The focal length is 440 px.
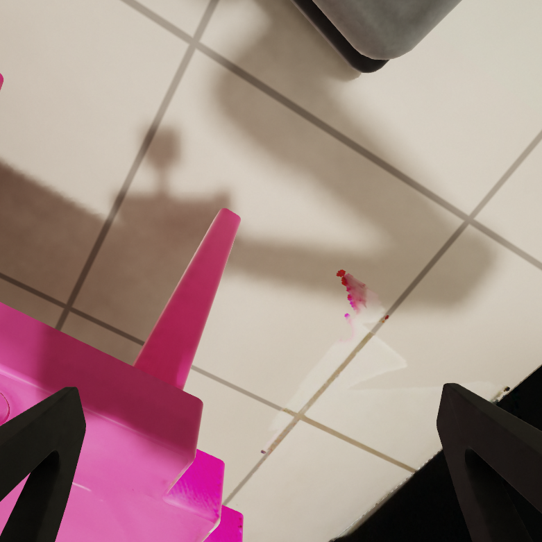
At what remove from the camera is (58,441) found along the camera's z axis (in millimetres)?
99

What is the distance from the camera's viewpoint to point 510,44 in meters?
0.561

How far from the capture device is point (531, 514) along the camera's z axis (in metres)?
0.687

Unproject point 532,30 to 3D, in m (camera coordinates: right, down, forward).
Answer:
(0.322, -0.298, 0.555)

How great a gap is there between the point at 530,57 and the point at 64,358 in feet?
2.092

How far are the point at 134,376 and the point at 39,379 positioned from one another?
4.9 cm

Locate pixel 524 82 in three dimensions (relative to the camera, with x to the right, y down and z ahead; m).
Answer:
(0.326, -0.245, 0.583)

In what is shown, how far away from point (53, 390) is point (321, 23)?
0.438m

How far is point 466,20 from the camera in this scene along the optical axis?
547 millimetres

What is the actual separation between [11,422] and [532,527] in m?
0.800

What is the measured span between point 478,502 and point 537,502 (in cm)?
2.1

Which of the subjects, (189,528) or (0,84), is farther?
(0,84)

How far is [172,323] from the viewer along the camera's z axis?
1.298 feet

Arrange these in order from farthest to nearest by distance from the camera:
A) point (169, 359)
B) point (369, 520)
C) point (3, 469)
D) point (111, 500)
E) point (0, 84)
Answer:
point (369, 520) → point (0, 84) → point (169, 359) → point (111, 500) → point (3, 469)

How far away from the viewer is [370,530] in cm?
94.1

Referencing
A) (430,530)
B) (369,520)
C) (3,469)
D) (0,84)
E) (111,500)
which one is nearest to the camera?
(3,469)

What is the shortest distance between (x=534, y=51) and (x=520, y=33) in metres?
0.030

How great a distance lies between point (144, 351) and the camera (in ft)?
1.174

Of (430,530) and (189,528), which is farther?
(430,530)

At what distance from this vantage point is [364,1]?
37.5 cm

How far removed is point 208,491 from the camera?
0.257 meters

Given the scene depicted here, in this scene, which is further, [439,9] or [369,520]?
[369,520]

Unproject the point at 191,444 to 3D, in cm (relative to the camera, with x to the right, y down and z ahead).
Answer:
(-4.1, 8.8, 22.9)
